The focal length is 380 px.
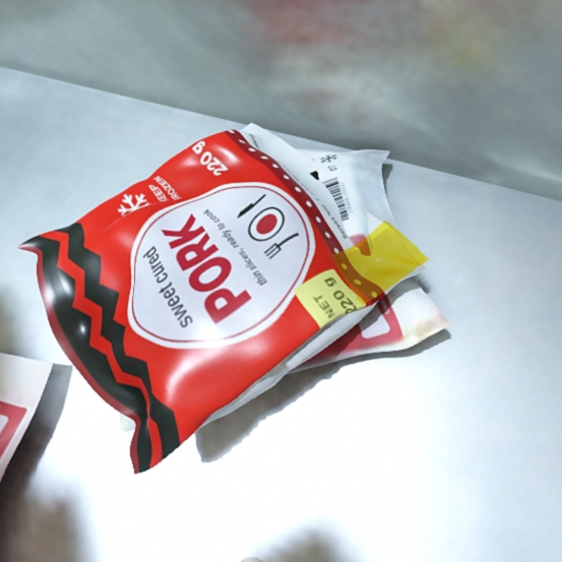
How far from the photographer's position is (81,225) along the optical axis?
0.190 meters

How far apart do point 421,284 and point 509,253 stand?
5.1cm

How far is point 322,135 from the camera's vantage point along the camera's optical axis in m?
0.246

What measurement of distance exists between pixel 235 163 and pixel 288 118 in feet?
0.233

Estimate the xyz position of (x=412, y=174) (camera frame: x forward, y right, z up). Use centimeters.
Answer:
(23.4, 8.2, 6.7)

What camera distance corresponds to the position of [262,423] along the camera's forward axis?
196mm

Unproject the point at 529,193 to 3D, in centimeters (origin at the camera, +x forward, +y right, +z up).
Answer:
(21.8, 14.4, 5.1)

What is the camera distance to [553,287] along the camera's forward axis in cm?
19.8

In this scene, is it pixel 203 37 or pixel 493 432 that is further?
pixel 203 37

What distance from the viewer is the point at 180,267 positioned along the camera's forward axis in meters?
0.168

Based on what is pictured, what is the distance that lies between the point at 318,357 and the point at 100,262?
116mm

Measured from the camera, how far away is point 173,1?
0.197m

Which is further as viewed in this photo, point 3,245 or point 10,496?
point 3,245

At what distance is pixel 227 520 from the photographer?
0.594ft

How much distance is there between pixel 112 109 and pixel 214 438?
0.255 metres

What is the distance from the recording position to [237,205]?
0.610ft

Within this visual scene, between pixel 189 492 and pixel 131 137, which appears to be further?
pixel 131 137
